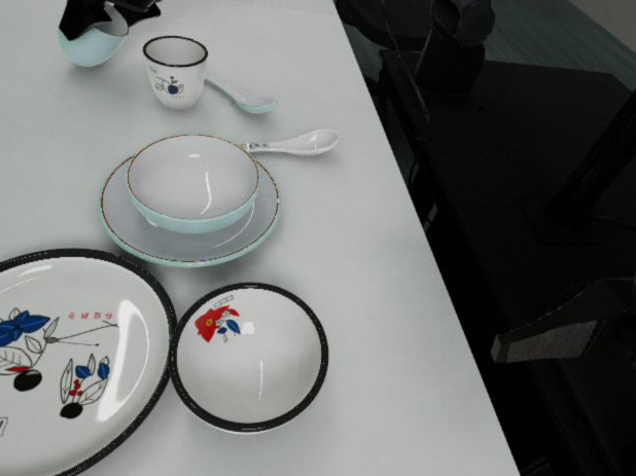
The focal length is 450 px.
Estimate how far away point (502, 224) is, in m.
0.57
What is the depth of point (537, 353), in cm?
27.3
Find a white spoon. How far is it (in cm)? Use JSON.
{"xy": [321, 143], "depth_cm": 58.5}
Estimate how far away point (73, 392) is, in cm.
32.4
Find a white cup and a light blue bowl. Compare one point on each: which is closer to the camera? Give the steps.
White cup: pixel (179, 82), depth ≈ 55.4 cm
Light blue bowl: pixel (219, 196), depth ≈ 48.3 cm
Depths: 48.3 < 55.4
Closer: light blue bowl
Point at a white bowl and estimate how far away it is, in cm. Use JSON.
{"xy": [228, 349], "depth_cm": 36.7}
